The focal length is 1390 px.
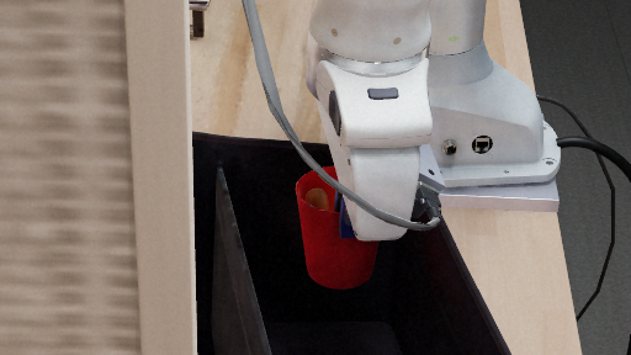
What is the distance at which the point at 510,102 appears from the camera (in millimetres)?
1511

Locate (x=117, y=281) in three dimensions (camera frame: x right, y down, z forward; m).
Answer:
(-0.076, 0.040, 0.536)

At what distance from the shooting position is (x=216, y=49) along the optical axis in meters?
1.837

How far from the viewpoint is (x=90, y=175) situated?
20.18 inches

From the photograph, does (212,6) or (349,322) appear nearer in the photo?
(349,322)

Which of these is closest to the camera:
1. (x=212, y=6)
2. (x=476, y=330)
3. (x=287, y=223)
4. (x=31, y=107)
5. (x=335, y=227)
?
(x=31, y=107)

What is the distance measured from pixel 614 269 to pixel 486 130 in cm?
137.8

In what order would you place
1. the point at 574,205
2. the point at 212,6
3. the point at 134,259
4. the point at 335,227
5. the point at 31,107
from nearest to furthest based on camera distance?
the point at 31,107 < the point at 134,259 < the point at 335,227 < the point at 212,6 < the point at 574,205

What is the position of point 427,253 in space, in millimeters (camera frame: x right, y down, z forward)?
(93, 63, 1158)

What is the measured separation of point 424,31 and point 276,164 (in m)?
0.280

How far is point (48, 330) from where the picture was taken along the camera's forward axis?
1.801ft

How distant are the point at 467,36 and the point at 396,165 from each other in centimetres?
53.9

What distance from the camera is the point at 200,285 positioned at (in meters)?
1.278

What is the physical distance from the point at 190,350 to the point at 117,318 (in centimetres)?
3.1

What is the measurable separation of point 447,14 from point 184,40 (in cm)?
99.2

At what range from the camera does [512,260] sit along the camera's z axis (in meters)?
1.427

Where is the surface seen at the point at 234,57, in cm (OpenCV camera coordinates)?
(-10.6, -15.8, 181.9)

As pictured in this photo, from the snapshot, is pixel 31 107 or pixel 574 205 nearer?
pixel 31 107

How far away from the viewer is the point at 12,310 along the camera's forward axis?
54.4cm

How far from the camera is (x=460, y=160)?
1524mm

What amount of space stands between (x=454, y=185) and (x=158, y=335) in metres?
0.993

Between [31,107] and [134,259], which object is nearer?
[31,107]

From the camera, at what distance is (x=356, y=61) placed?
3.158ft
